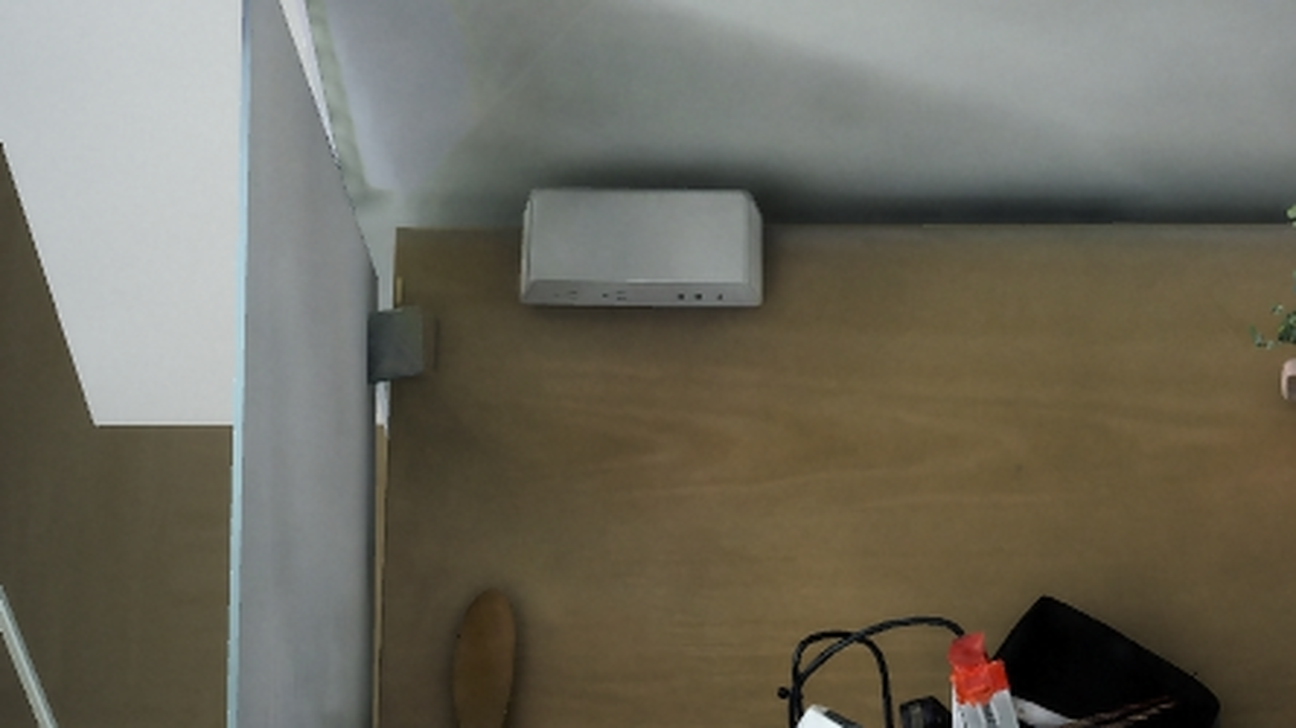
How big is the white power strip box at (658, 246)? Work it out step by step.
Physical size ≈ 19.0 cm
Edges: (522, 246), (762, 246)
Apparent size = 762 − 522 = 240 px
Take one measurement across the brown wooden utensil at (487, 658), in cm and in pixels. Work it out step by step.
Physical size ≈ 4.7 cm
Edges: (454, 658), (515, 658)
Apparent size = 515 − 454 = 61 px
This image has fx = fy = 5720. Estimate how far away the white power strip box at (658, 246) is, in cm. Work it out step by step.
Depth = focal length × physical size ÷ apparent size = 5720 × 19.0 ÷ 240 = 452.8 cm
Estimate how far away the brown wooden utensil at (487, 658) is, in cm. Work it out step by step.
Depth = focal length × physical size ÷ apparent size = 5720 × 4.7 ÷ 61 = 440.7 cm
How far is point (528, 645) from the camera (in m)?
4.421
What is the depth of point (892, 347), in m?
4.514
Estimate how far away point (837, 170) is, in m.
4.529
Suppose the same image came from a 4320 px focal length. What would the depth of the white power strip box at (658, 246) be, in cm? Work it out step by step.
Depth = focal length × physical size ÷ apparent size = 4320 × 19.0 ÷ 240 = 342.0 cm
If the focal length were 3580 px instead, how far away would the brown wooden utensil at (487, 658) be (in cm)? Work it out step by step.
Depth = focal length × physical size ÷ apparent size = 3580 × 4.7 ÷ 61 = 275.8 cm
